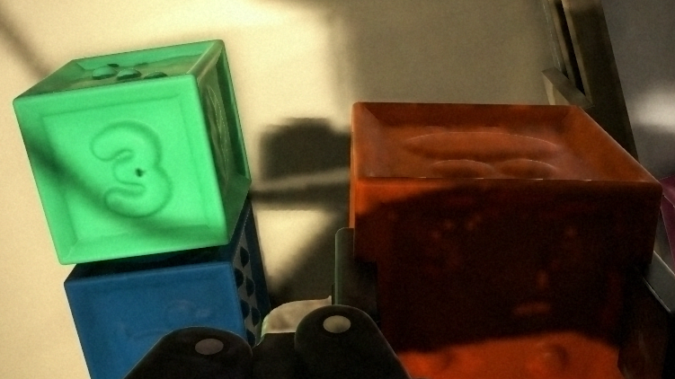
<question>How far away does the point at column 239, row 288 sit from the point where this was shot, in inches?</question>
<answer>Around 11.0 in.</answer>
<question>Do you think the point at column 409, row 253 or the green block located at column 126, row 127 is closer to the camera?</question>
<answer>The point at column 409, row 253.</answer>
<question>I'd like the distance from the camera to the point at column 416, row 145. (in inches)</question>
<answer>Around 6.6 in.</answer>
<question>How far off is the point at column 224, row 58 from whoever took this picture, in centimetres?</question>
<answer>Around 28.1 cm.</answer>
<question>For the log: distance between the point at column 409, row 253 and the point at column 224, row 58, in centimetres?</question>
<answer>Around 15.2 cm.</answer>
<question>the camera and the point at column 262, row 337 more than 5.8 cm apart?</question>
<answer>Yes.</answer>
